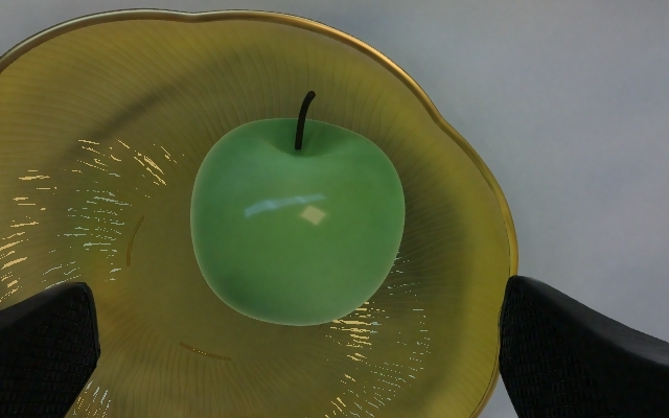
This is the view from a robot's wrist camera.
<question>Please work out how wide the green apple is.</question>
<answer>roughly 7.2 centimetres</answer>
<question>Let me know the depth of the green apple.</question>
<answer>roughly 15.5 centimetres</answer>
